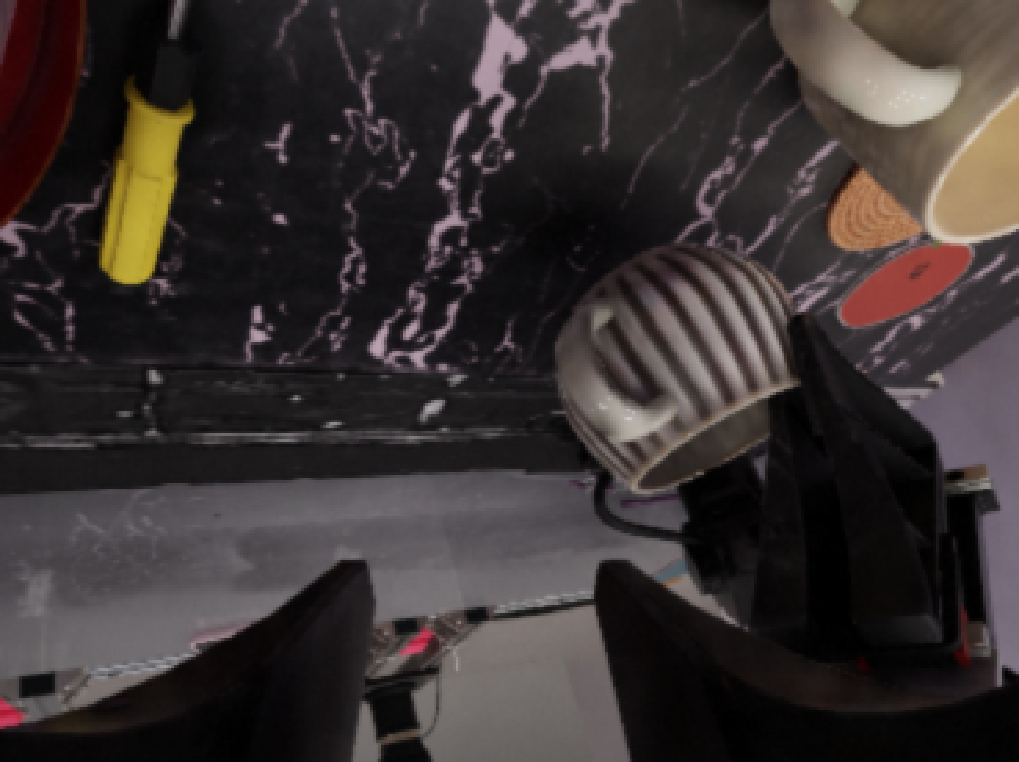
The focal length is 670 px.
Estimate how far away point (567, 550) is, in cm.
79.5
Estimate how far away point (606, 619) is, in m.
0.140
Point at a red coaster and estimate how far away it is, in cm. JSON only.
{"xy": [923, 266], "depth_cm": 43.8}
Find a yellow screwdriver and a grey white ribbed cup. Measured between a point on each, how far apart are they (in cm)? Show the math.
Yellow screwdriver: at (133, 205), depth ≈ 23.6 cm
Grey white ribbed cup: at (700, 376), depth ≈ 24.3 cm
Offset in the image plane ≈ 20.9 cm
Depth offset = 24.3 − 23.6 = 0.7 cm
Straight-line distance = √(offset in the image plane² + depth offset²) = √(20.9² + 0.7²) = 20.9 cm
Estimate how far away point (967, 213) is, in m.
0.263
